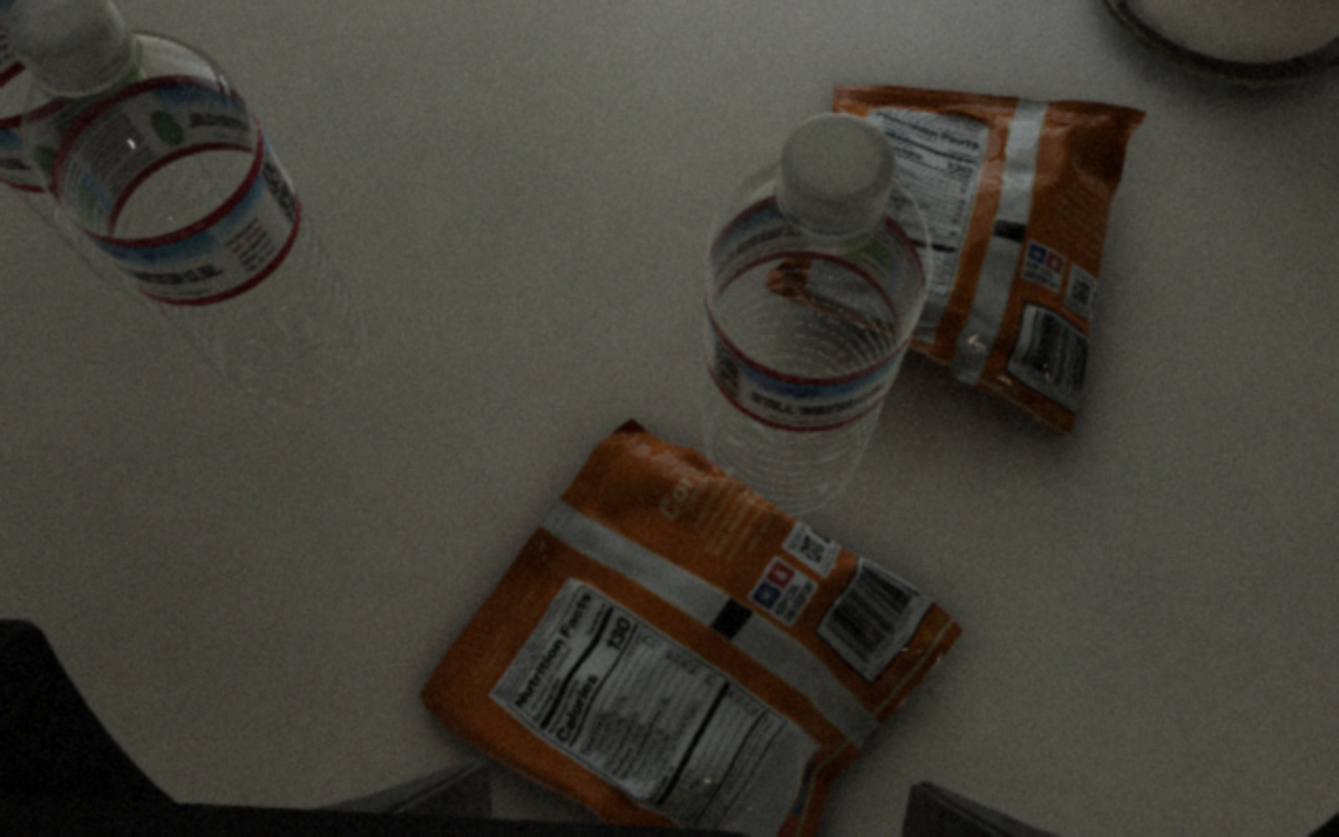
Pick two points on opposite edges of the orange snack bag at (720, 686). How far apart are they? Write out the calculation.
True size ≈ 14.4 cm
Edge pixels: (525, 544), (840, 773)
Size in the image = √((840 - 525)² + (773 - 544)²) = 389 px
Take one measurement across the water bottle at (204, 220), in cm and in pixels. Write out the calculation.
True size ≈ 6.2 cm
Edge pixels: (129, 283), (278, 161)
Size in the image = √((278 - 129)² + (283 - 161)²) = 193 px
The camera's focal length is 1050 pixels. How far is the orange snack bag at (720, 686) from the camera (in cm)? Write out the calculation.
Depth = focal length × true size / size in the image = 1050 × 14.4 / 389 = 38.9 cm
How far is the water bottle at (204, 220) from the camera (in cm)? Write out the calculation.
Depth = focal length × true size / size in the image = 1050 × 6.2 / 193 = 33.7 cm
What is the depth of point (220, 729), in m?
0.395
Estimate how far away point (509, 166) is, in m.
0.496
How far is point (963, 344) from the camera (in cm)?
41.8
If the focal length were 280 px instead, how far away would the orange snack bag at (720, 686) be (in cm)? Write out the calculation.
Depth = focal length × true size / size in the image = 280 × 14.4 / 389 = 10.4 cm
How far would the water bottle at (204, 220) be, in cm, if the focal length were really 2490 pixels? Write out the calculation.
Depth = focal length × true size / size in the image = 2490 × 6.2 / 193 = 80.0 cm
